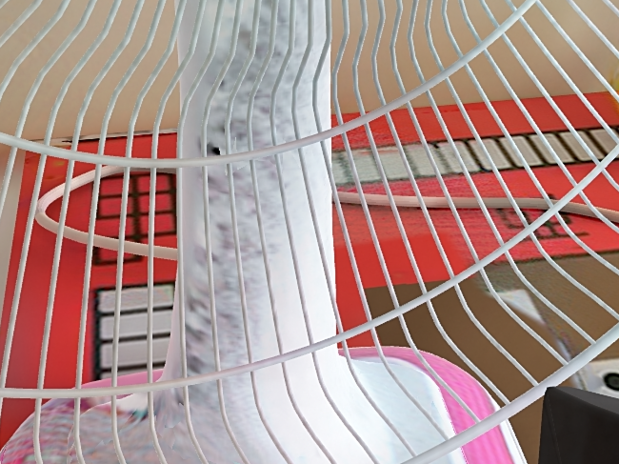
> Could you check if point 227,391 is closer to the camera than 30 inches? Reply YES or NO.
YES
> Between point 104,247 and point 481,46, what's closest to the camera?
point 481,46
> Please tell me the depth of point 158,385 as seen from the camera.
10.4 inches
